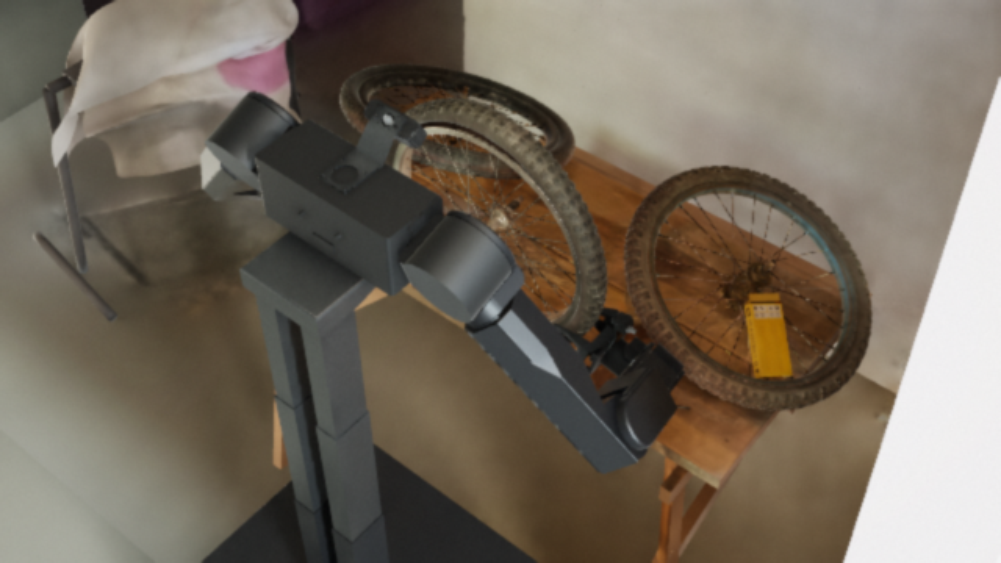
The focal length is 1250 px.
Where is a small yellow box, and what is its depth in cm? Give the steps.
Pixel: (762, 307)
Edges: (761, 294), (774, 378)
Apparent size = √((774 - 761)² + (378 - 294)²) = 85 px
Physical size ≈ 15.3 cm
Distance from the camera = focal length · physical size / apparent size = 1250 · 15.3 / 85 = 225.0 cm
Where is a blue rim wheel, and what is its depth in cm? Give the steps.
Pixel: (690, 182)
Edges: (652, 190), (846, 384)
Apparent size = √((846 - 652)² + (384 - 190)²) = 274 px
Physical size ≈ 49.3 cm
Distance from the camera = focal length · physical size / apparent size = 1250 · 49.3 / 274 = 224.9 cm
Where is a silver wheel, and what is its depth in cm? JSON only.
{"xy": [505, 219], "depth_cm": 218.7}
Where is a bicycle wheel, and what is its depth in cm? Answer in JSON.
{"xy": [545, 119], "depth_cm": 272.6}
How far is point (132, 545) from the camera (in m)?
2.857
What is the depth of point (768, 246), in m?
2.977
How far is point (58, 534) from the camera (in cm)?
287.5
